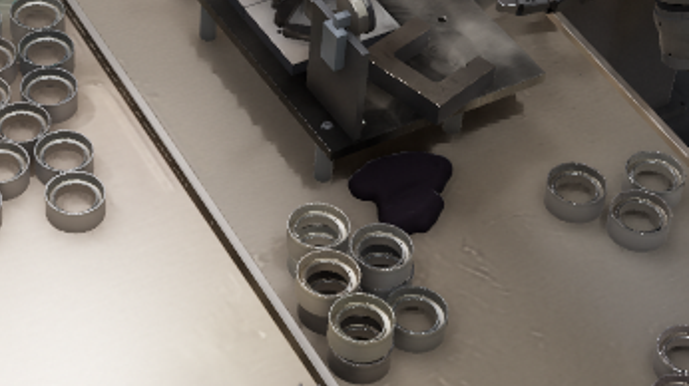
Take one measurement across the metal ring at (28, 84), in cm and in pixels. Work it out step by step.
True size ≈ 7.0 cm
Opposite edges: (19, 96), (77, 96)
Apparent size = 77 - 19 = 58 px
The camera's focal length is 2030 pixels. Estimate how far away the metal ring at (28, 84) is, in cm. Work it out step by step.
Distance from the camera = focal length · true size / apparent size = 2030 · 7.0 / 58 = 245.0 cm
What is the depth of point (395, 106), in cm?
238.5
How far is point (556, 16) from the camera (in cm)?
262.7
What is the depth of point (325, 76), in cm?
235.3
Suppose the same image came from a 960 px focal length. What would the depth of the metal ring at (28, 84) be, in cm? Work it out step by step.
Distance from the camera = focal length · true size / apparent size = 960 · 7.0 / 58 = 115.9 cm
